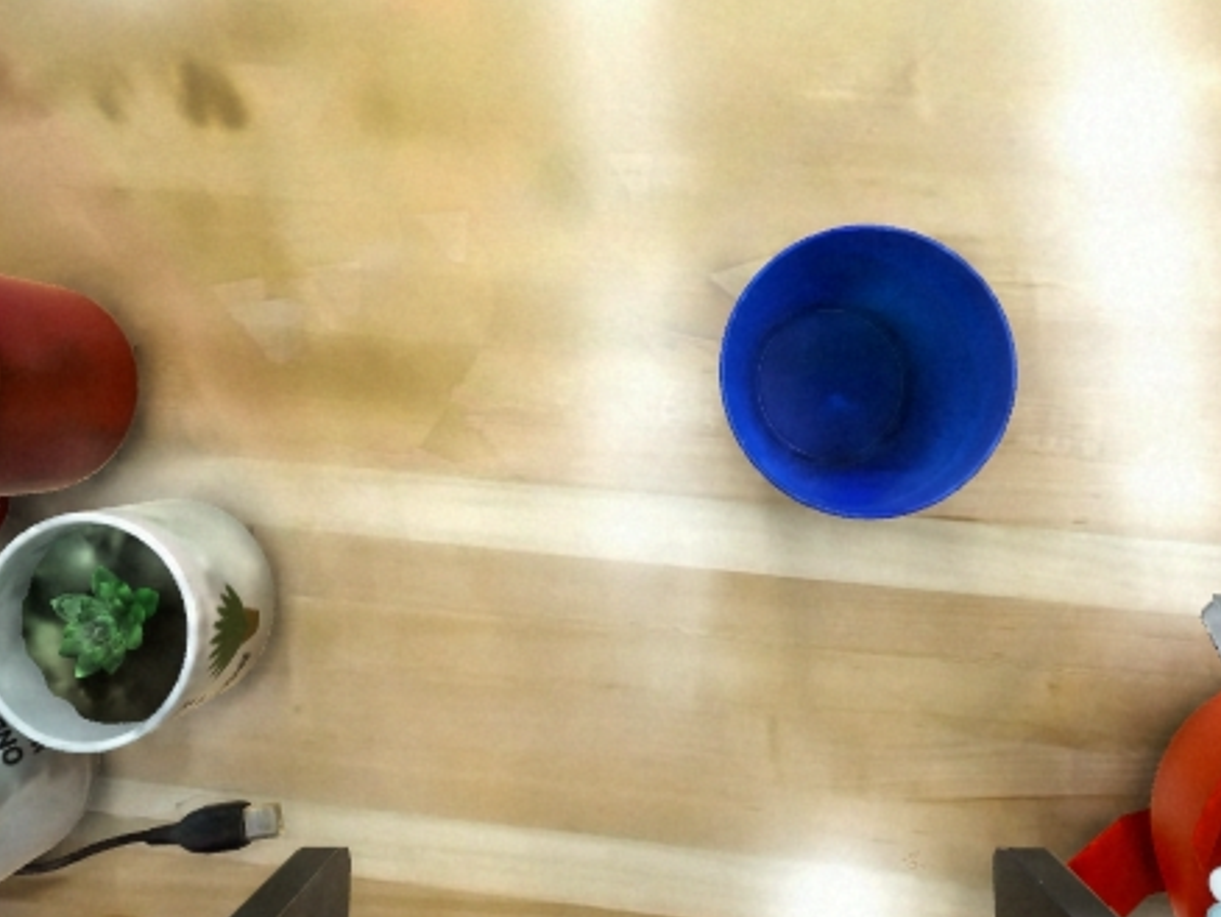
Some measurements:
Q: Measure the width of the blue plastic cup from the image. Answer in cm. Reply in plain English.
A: roughly 8.2 centimeters
